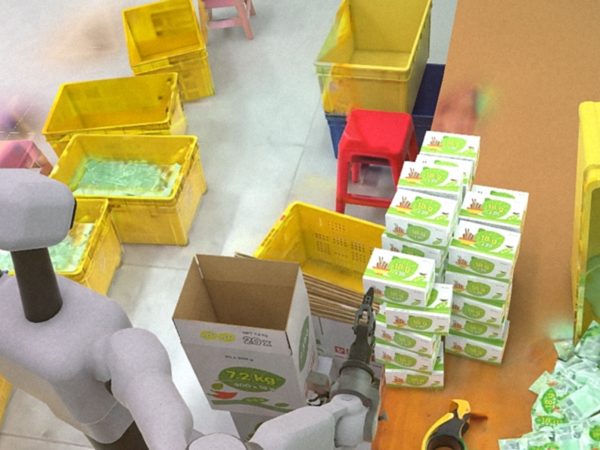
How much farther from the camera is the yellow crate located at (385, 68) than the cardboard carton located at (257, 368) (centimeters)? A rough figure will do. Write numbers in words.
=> Eighty-eight centimetres
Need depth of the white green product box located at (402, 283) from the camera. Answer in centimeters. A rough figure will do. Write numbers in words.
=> One hundred fifty-six centimetres
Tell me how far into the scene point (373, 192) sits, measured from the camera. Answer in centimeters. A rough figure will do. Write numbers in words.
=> Three hundred twenty-one centimetres
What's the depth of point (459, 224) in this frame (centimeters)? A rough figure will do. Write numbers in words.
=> One hundred sixty-five centimetres
